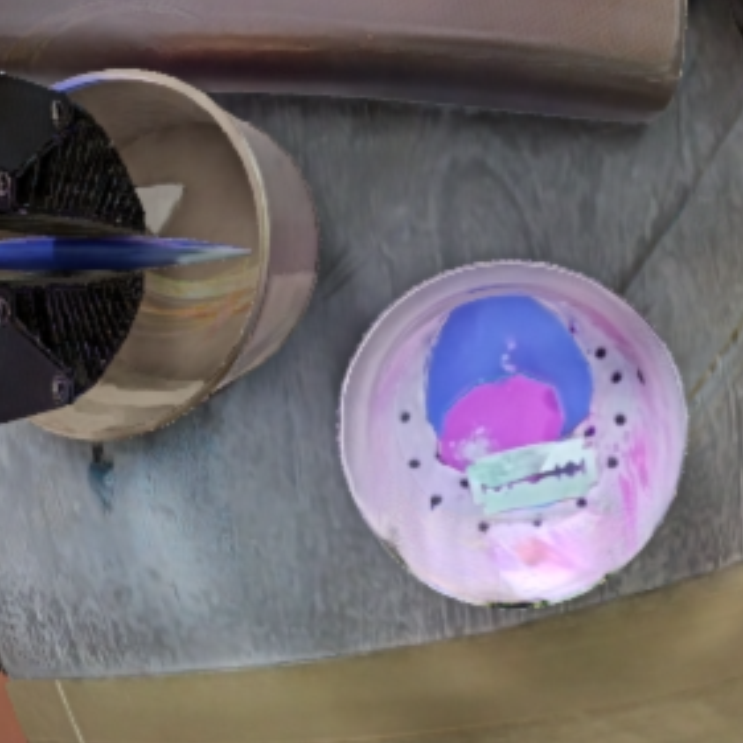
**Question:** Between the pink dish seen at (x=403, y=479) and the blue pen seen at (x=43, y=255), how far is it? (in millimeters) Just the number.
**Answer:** 136

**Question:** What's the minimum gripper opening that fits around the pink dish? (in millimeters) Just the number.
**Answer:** 107

